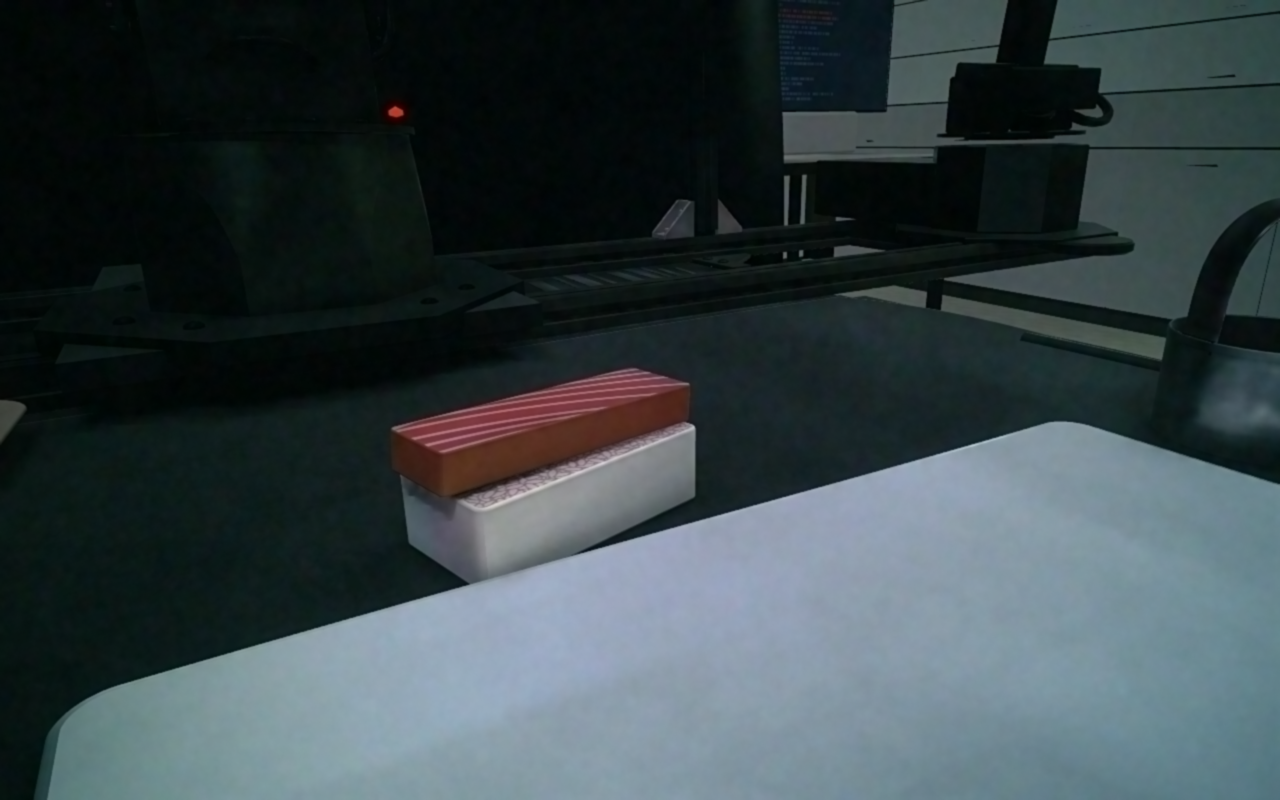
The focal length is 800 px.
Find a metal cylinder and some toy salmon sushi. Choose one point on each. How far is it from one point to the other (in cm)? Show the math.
Metal cylinder: at (1240, 406), depth: about 23.4 cm
Toy salmon sushi: at (506, 447), depth: about 18.0 cm
Difference in the image plane: about 20.5 cm
Depth difference = 23.4 - 18.0 = 5.4 cm
Straight-line distance = sqrt(difference in the image plane^2 + depth difference^2) = sqrt(20.5^2 + 5.4^2) = 21.2 cm
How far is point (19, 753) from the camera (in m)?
0.135
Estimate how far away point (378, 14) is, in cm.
53.5
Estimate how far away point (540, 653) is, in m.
0.149
